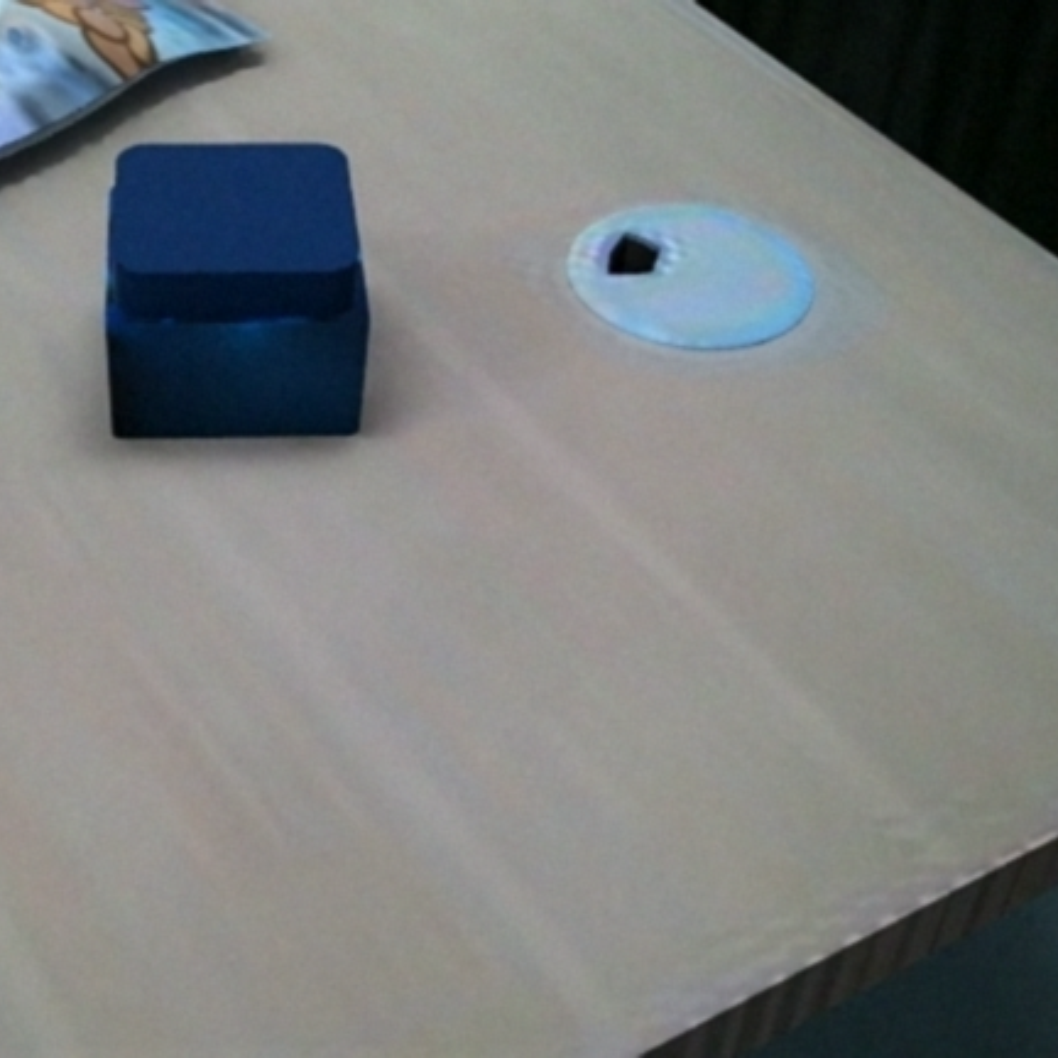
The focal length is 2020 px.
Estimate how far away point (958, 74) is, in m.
1.165
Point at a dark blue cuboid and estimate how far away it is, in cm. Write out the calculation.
Position in the image: (211, 331)
Endpoints: (237, 142), (237, 438)
Span in pixels = 438 − 142 = 296 px
True span ≈ 7.8 cm
Depth = focal length × true span / span in pixels = 2020 × 7.8 / 296 = 53.2 cm
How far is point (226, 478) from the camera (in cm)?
50.1
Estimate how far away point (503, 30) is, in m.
0.676
